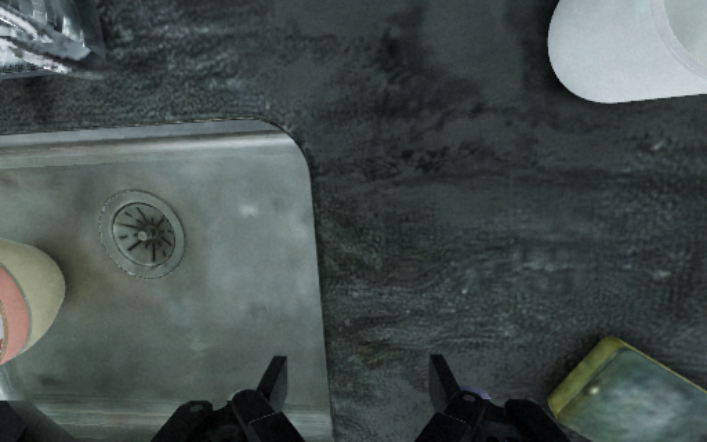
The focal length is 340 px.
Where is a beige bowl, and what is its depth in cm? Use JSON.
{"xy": [50, 286], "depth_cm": 40.5}
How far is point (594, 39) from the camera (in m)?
0.149
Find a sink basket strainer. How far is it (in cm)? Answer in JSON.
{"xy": [151, 231], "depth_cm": 44.2}
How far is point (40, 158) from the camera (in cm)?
40.7
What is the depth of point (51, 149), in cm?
39.6
